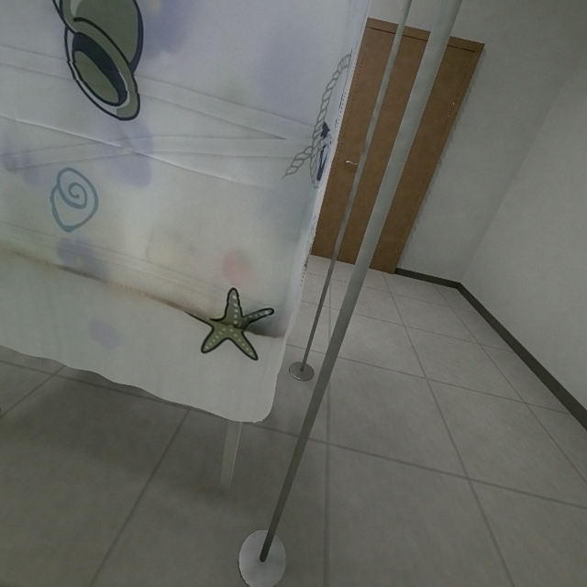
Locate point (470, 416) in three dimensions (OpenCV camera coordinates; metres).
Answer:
(0.939, 0.652, 1.536)

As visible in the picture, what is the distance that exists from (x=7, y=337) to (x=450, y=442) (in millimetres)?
1697

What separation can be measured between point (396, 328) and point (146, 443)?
1.78m

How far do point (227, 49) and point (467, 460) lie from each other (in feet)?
5.37

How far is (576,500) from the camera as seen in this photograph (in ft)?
4.02

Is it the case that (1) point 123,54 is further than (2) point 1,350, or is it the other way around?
(2) point 1,350

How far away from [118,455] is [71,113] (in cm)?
103.8

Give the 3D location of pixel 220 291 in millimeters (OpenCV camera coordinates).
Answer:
(-140, -4, 559)

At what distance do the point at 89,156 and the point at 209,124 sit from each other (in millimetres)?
236

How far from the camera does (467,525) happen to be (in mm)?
1043

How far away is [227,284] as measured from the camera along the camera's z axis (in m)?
0.55

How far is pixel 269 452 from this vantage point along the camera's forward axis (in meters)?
1.13

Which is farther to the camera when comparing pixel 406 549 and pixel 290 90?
pixel 406 549

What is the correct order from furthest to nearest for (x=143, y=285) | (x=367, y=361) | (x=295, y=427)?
(x=367, y=361) → (x=295, y=427) → (x=143, y=285)

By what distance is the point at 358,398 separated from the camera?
4.868 feet

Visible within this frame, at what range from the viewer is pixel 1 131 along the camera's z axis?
0.51 meters

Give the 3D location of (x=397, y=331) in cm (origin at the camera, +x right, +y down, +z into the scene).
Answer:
(78.1, 28.6, 217.9)

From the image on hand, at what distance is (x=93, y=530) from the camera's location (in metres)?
0.82

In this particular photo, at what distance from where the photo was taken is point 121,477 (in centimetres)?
95.0

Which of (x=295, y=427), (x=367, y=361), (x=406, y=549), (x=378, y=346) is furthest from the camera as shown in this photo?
(x=378, y=346)

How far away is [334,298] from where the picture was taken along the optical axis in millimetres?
2452

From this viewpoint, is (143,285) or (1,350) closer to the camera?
(143,285)

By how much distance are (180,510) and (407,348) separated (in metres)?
1.61
